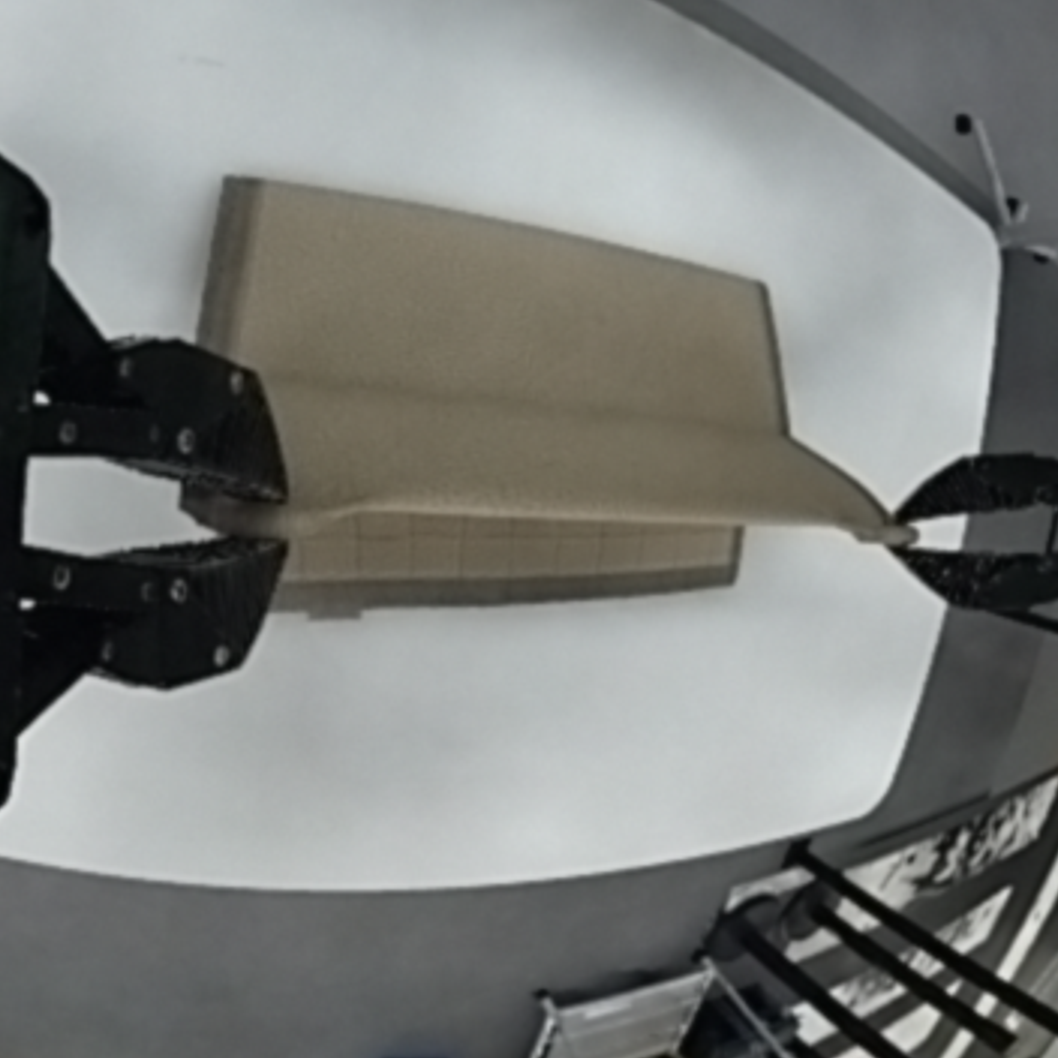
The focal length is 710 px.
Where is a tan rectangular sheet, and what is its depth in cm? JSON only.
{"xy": [416, 332], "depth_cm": 32.8}
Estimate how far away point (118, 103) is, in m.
0.289
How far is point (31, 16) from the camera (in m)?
0.262
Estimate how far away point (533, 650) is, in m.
0.409
